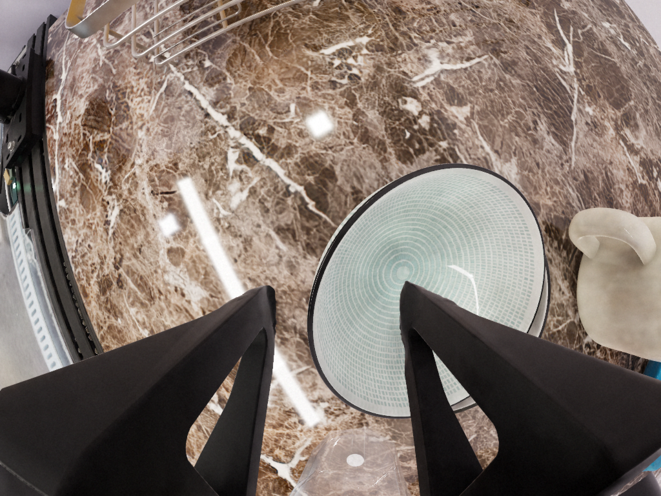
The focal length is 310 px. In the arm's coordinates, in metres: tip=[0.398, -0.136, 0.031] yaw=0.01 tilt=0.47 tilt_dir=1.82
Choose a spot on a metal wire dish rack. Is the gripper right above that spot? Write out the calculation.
Metal wire dish rack: at (83, 24)
Going straight down, the gripper lands at: (346, 286)
Error right in the picture ~ -0.143 m
Error up in the picture ~ 0.145 m
Picture right, in the arm's axes = (cos(yaw), sin(yaw)) = (cos(0.01), sin(0.01)) = (1.000, 0.010)
Picture up, in the arm's axes = (-sin(yaw), cos(yaw)) = (-0.010, 1.000)
Move = error right * picture right + error up * picture up = -0.143 * (1.000, 0.010) + 0.145 * (-0.010, 1.000) = (-0.144, 0.144) m
New position = tip + move = (0.398, -0.136) + (-0.144, 0.144) = (0.254, 0.008) m
Distance to move = sqrt((-0.144)**2 + 0.144**2) = 0.204 m
Lined up (within 0.02 m)? 0.204 >= 0.02, so no
